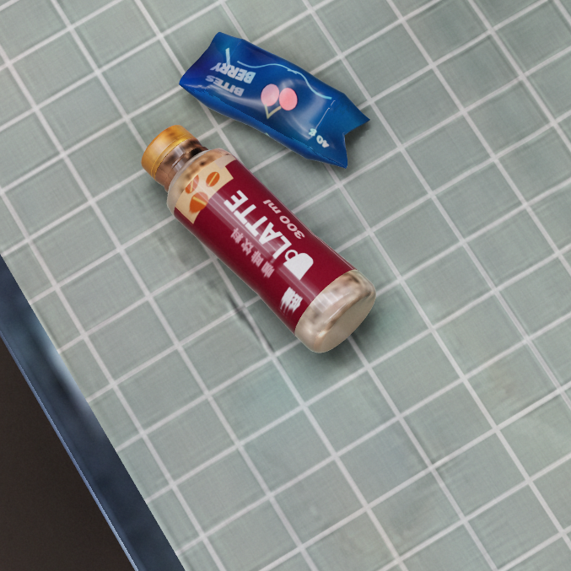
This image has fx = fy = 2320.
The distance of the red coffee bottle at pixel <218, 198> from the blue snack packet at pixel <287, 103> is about 0.09 m.
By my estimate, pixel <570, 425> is 1.45 m from the camera.
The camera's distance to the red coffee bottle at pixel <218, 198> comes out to 1.46 m.
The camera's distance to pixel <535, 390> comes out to 1.46 m.
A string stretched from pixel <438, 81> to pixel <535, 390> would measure 0.22 m.
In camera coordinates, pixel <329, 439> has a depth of 1.46 m.
